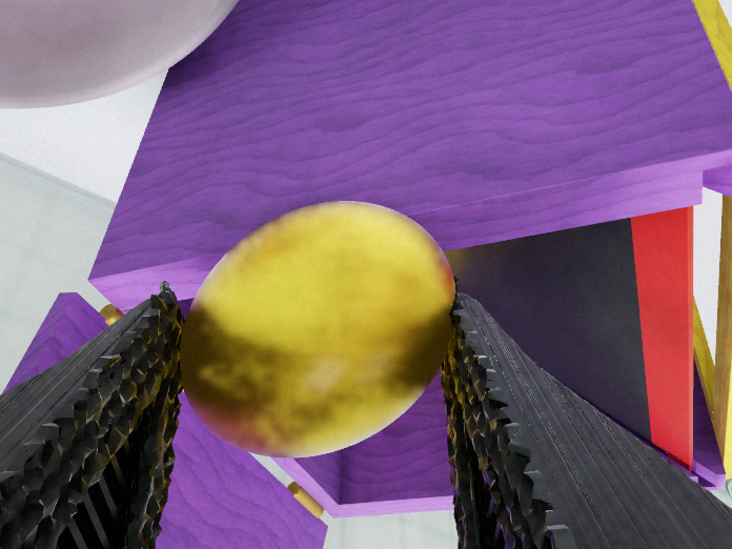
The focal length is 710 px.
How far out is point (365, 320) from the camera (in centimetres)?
11.0

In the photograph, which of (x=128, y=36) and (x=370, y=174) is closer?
(x=370, y=174)

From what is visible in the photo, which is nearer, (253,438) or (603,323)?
(253,438)

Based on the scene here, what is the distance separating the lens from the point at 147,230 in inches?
7.12

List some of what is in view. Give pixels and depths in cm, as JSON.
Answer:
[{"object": "gold egg", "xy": [281, 312], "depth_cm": 11.1}]

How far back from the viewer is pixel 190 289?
0.582 feet

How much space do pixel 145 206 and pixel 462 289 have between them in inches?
5.89

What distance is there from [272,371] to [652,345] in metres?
0.14

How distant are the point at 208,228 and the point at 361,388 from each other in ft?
0.25

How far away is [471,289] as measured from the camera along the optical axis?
289 mm

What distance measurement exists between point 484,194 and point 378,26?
0.08 m

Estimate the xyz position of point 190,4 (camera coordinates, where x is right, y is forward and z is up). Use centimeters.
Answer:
(-5.3, 21.4, 8.2)

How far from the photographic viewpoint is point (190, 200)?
0.18 meters

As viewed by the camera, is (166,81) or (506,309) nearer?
(166,81)

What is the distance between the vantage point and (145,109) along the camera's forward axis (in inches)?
12.55

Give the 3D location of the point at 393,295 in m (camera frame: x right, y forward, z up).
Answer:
(0.004, 0.111, -0.003)

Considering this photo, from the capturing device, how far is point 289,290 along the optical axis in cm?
11.1

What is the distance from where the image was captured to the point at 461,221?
0.15m
